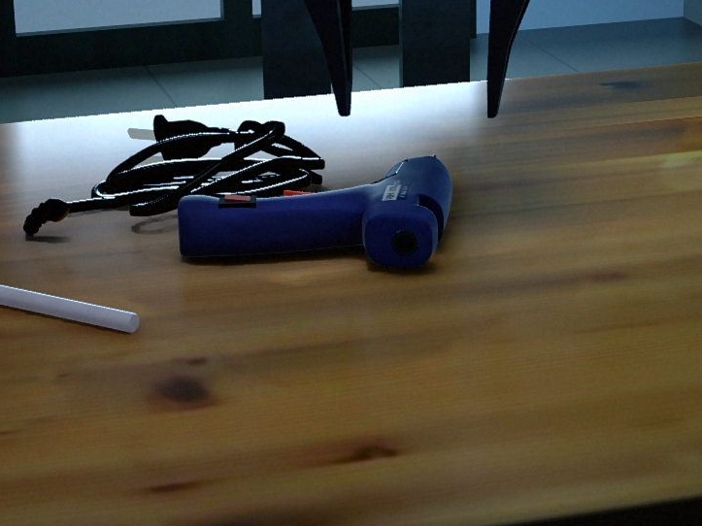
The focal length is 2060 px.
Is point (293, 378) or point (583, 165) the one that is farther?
point (583, 165)

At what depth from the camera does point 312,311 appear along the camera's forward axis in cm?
77.8

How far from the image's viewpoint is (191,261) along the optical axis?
0.834m

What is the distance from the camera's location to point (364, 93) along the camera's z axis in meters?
1.082

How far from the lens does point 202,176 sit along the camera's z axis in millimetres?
881

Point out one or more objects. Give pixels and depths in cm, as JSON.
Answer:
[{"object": "white glue stick", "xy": [101, 318], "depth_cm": 76.3}, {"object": "black power cord", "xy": [162, 175], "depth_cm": 91.4}, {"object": "blue glue gun", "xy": [290, 224], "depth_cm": 82.8}]

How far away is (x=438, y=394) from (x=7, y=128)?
0.403m

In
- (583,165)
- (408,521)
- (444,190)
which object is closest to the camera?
(408,521)

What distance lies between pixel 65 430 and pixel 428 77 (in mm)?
749

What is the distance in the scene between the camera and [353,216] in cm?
82.9

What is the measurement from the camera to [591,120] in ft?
3.358

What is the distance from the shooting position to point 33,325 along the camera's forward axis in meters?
0.769

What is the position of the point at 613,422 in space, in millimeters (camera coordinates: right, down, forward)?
(86, 52, 675)

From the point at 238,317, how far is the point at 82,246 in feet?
0.362

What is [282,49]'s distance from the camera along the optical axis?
1.382 metres

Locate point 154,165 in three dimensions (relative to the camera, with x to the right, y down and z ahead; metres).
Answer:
(-0.086, -0.043, 0.905)

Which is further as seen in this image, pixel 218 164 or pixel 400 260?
pixel 218 164

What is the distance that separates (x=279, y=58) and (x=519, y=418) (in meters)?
0.737
